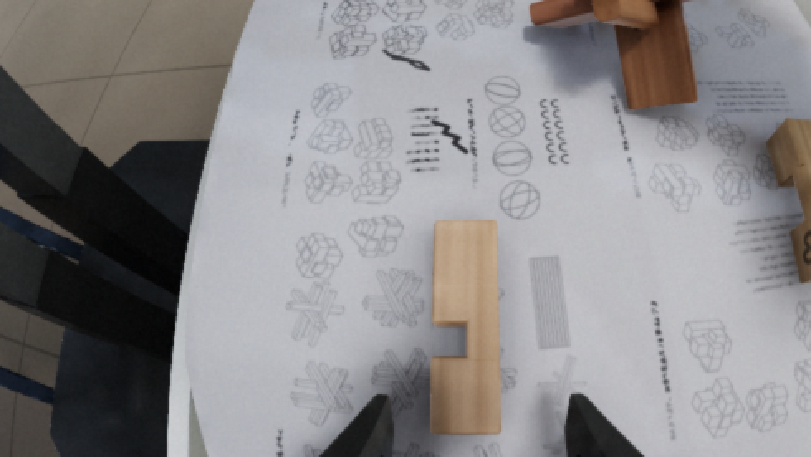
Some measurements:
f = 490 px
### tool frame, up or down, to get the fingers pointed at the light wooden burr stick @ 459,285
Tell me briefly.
It's up in the gripper's frame.

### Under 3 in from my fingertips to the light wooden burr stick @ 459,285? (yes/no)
Yes.

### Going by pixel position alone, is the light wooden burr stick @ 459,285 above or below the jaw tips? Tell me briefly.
The light wooden burr stick @ 459,285 appears above the jaw tips in the image.

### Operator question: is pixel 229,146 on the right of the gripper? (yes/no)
No.

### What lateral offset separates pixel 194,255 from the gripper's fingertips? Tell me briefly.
From here, 4.1 in left.

